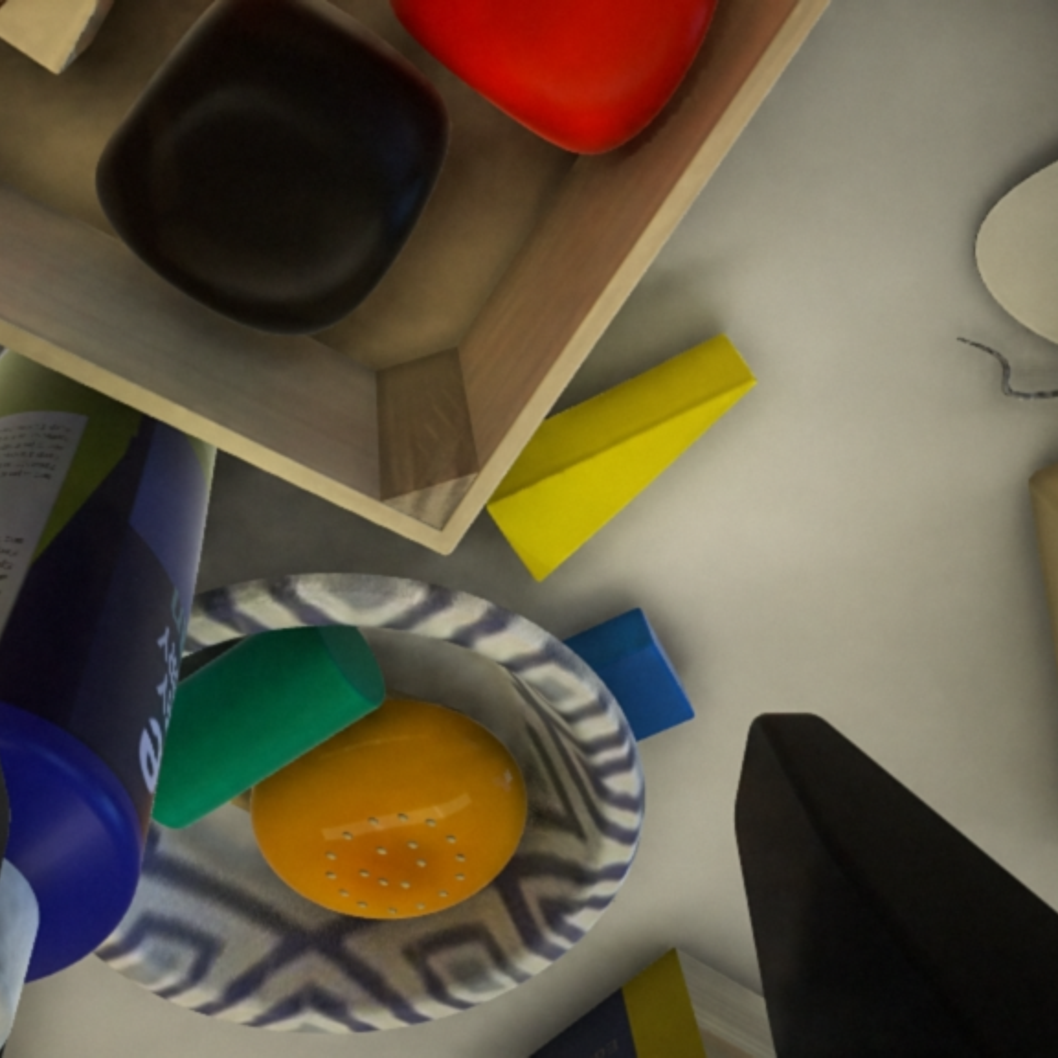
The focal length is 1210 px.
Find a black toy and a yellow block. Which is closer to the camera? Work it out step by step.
Black toy: at (269, 206), depth ≈ 19.5 cm
Yellow block: at (612, 452), depth ≈ 25.0 cm
Compare the depths: 19.5 < 25.0
Closer to the camera: black toy
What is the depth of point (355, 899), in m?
0.31
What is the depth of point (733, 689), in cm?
32.3
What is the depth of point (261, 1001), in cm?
32.5
